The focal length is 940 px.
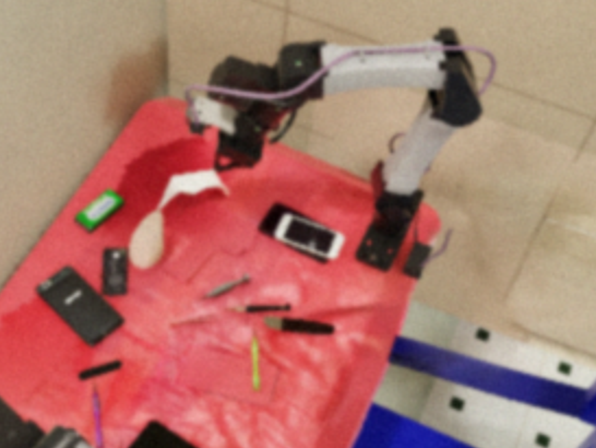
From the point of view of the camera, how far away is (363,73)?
136.9 centimetres

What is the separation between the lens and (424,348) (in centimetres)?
170.8

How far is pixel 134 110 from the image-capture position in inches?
75.73

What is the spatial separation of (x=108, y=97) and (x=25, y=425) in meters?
0.881

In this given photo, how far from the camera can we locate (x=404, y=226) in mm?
1705

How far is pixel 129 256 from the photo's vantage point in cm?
166.8

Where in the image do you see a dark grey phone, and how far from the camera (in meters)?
(75, 287), 1.647 meters

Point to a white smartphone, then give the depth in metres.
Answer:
[311, 237], 1.742 metres

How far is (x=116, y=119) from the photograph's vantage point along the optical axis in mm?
1857

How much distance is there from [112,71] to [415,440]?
906 millimetres

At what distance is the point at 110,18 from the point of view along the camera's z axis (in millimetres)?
1652

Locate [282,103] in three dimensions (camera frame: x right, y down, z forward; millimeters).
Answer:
(-22, -175, 1371)

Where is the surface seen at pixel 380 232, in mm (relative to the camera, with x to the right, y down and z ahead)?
(152, 16, 1721)

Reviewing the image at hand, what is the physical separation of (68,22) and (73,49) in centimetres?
6.0

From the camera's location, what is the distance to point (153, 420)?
152.3 cm
